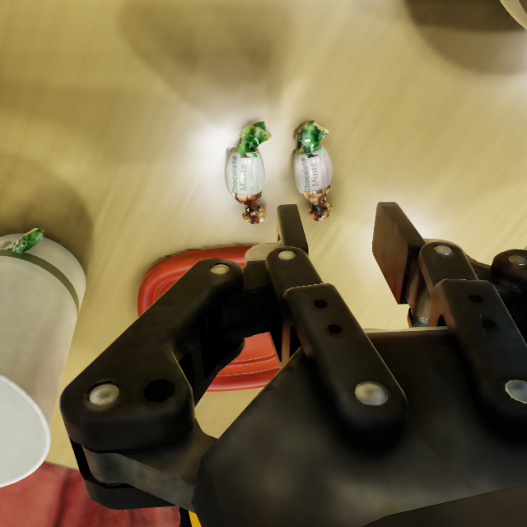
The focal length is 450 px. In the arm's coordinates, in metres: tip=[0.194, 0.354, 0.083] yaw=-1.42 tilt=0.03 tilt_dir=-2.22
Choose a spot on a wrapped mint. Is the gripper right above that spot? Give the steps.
Wrapped mint: at (311, 180)
Spot straight below the gripper: (306, 163)
Error right in the picture ≈ 0.003 m
Error up in the picture ≈ -0.009 m
Picture right, in the arm's axes = (cos(yaw), sin(yaw)) = (cos(-1.42), sin(-1.42)) = (0.150, -0.989)
Picture up, in the arm's axes = (-sin(yaw), cos(yaw)) = (0.989, 0.150)
Move = error right * picture right + error up * picture up = 0.003 * (0.150, -0.989) + (-0.009) * (0.989, 0.150) = (-0.008, -0.004) m
Goal = tip + move = (0.194, 0.354) + (-0.008, -0.004) = (0.186, 0.350) m
Distance to move = sqrt((-0.008)^2 + (-0.004)^2) = 0.009 m
Lined up (within 0.02 m)? 0.009 < 0.02, so yes
